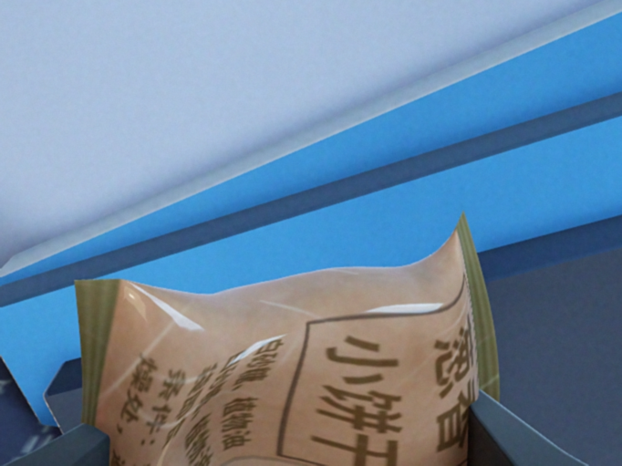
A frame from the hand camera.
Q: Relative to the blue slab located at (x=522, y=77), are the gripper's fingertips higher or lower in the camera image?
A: lower
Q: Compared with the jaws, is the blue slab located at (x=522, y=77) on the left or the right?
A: right
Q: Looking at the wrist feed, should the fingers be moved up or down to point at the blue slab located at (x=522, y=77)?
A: up
